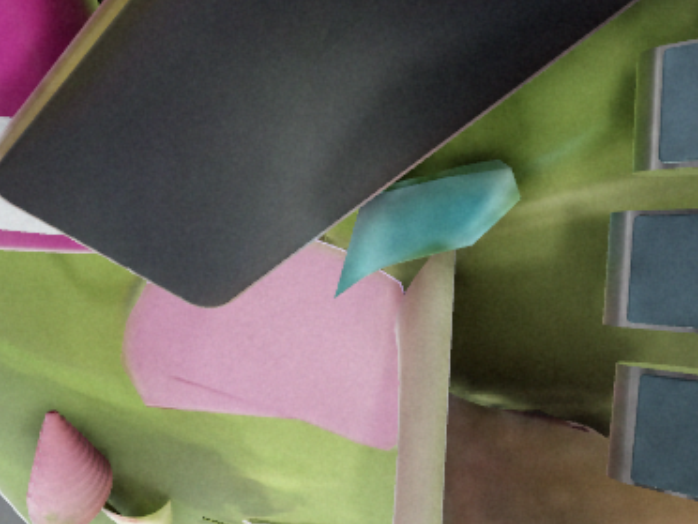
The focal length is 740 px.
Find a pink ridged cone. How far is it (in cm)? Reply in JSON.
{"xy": [53, 504], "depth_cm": 37.4}
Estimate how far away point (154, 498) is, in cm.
43.0
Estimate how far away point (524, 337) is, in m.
0.24
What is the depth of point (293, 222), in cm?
17.9
